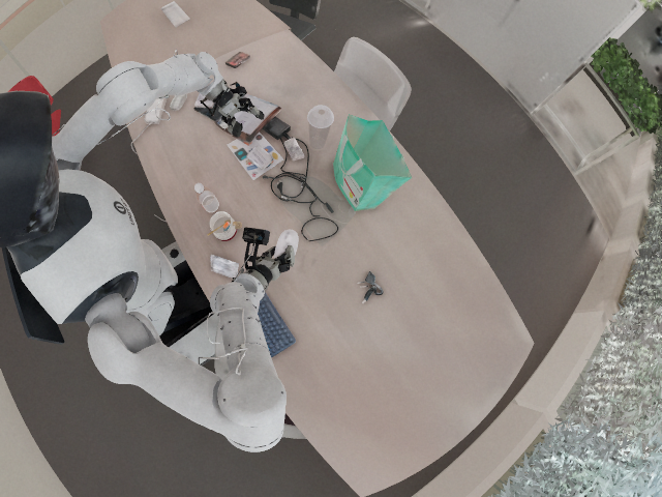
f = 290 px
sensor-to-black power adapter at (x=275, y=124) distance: 109.9 centimetres.
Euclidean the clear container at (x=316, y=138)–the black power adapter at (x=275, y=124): 20.0 centimetres.
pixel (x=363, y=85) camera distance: 131.6 centimetres.
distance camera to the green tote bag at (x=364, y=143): 101.5 centimetres.
